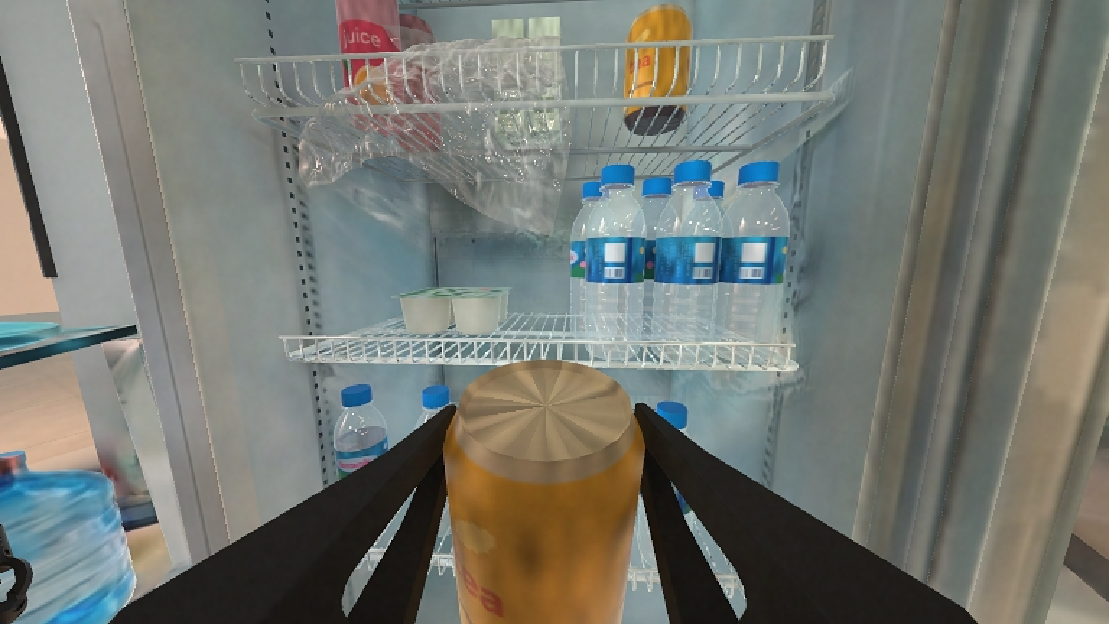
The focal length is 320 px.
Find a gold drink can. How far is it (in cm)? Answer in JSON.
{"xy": [559, 549], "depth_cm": 7.7}
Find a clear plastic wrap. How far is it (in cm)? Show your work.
Position in the image: (423, 106)
Edge pixels: (335, 93), (570, 139)
Size in the image = sqrt((570 - 335)^2 + (139 - 93)^2) = 239 px
Physical size: about 17.3 cm
Depth = focal length * physical size / size in the image = 320 * 17.3 / 239 = 23.2 cm
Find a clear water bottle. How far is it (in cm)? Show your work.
Position in the image: (685, 257)
Edge pixels: (683, 340), (692, 180)
Size in the image = sqrt((692 - 683)^2 + (340 - 180)^2) = 160 px
Physical size: about 13.5 cm
Depth = focal length * physical size / size in the image = 320 * 13.5 / 160 = 27.0 cm
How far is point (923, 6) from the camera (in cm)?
20.1
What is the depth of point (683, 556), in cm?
8.4
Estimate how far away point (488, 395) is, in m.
0.105
